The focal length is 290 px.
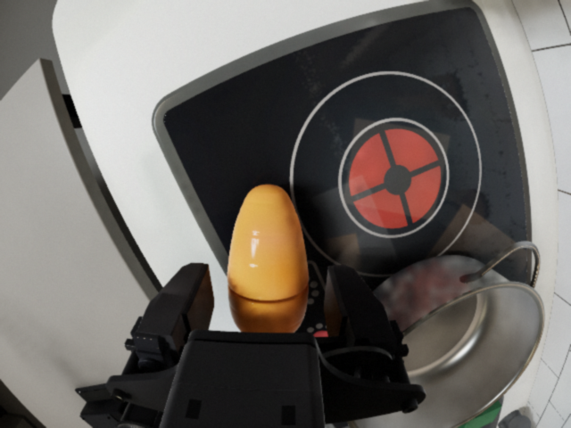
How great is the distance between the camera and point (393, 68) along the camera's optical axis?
119mm

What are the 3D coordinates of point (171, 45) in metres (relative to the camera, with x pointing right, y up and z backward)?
(-0.056, 0.083, -0.118)

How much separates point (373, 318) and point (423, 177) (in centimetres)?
8.2

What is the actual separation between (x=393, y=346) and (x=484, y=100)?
13.5 centimetres

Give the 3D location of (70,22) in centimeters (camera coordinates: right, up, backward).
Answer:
(-12.4, 11.1, -10.8)

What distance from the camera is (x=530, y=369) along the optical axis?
19.9cm

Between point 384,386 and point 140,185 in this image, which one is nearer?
point 384,386

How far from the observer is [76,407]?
1.220 ft

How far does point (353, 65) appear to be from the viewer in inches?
4.69

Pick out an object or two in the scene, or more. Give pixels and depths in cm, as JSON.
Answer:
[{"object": "carrot", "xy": [270, 246], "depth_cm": 10.8}]

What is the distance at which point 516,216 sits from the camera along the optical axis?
142 millimetres

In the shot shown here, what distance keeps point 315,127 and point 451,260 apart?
0.096 meters

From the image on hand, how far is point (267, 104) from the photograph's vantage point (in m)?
0.124

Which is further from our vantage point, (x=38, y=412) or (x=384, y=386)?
(x=38, y=412)

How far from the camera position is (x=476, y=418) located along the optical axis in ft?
0.515

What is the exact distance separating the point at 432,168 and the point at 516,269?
10.8 cm

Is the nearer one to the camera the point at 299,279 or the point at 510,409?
the point at 299,279

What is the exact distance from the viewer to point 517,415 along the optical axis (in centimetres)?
21.1
